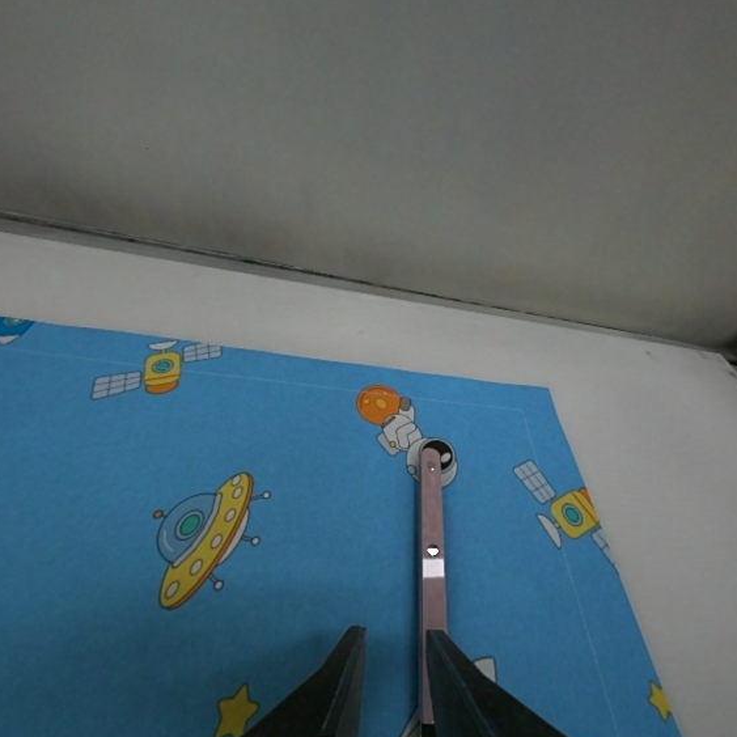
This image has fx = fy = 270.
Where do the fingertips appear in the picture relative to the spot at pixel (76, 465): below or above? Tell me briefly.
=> The fingertips appear below the spot at pixel (76, 465) in the picture.
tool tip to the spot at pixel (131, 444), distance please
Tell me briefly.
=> Close to 16.6 centimeters.
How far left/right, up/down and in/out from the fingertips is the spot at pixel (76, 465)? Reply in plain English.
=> 16.6 centimeters left, 3.1 centimeters up and 5.3 centimeters forward from the fingertips.
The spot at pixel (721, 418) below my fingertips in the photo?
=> No.
